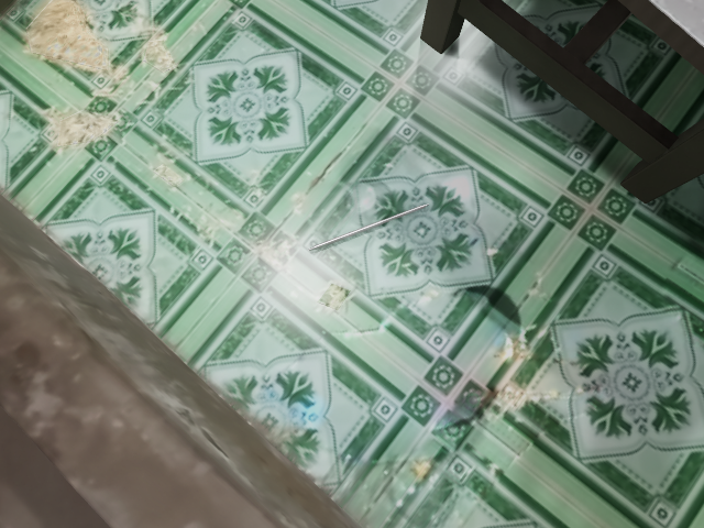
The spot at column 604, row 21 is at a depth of 566 millimeters.
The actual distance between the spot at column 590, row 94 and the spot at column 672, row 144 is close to 103 millimeters.
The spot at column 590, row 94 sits 554 millimeters from the camera.
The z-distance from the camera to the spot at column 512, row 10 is 566 millimeters.
